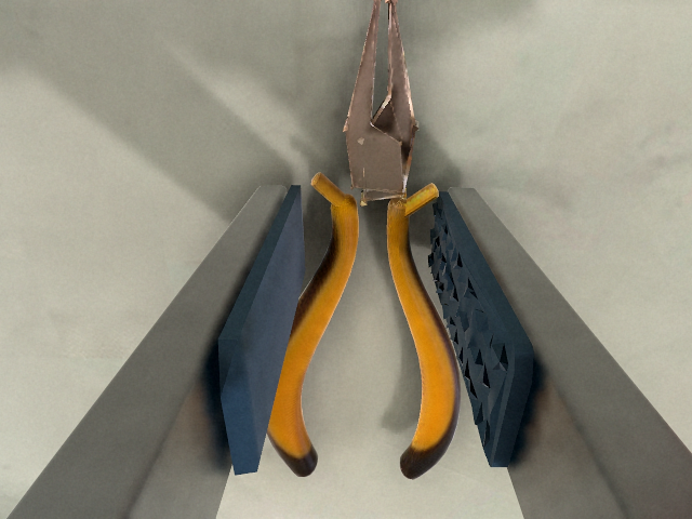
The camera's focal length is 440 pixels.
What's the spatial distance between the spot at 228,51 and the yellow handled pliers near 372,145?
Roughly 33 mm.
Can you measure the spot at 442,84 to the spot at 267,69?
Roughly 35 mm.
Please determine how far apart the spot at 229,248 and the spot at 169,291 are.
Roughly 54 mm.
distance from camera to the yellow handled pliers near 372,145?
Roughly 82 mm.
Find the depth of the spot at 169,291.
Roughly 111 mm.
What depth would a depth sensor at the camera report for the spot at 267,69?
Roughly 87 mm.
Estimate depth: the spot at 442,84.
Roughly 87 mm.
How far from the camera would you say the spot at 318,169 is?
Roughly 95 mm.
